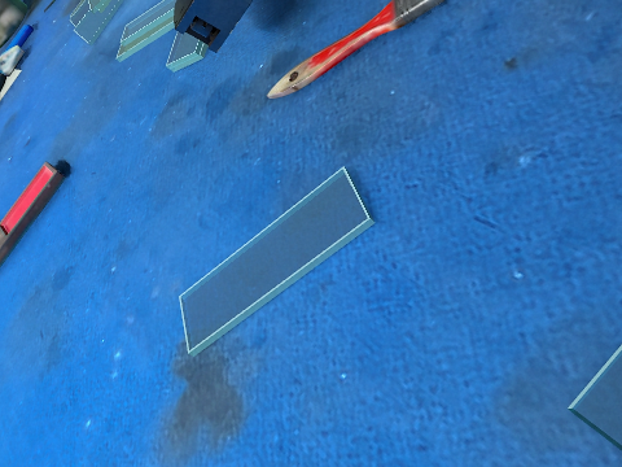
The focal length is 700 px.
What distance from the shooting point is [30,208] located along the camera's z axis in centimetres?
67.5

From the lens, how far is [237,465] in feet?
1.187

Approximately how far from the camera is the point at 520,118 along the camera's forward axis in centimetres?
36.4

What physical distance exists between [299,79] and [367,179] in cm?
12.3

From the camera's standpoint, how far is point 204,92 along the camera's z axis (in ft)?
1.954

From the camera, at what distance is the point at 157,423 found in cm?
41.7

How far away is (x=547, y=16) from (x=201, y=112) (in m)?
0.292

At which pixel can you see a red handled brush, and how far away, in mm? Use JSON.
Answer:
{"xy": [290, 81], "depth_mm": 509}

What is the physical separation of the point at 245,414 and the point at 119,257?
218 millimetres

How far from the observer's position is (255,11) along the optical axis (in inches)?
24.12

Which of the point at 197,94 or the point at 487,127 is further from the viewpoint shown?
the point at 197,94

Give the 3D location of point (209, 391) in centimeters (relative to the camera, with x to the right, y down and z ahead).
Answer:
(-5.9, 9.1, 40.3)

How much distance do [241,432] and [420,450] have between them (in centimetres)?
10.9

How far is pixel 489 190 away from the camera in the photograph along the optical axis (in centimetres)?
35.3

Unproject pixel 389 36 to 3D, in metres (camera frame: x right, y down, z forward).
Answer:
(0.052, -0.131, 0.470)

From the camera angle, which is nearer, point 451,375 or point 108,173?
point 451,375

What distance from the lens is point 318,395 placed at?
353 millimetres

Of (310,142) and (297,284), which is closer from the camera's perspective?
(297,284)
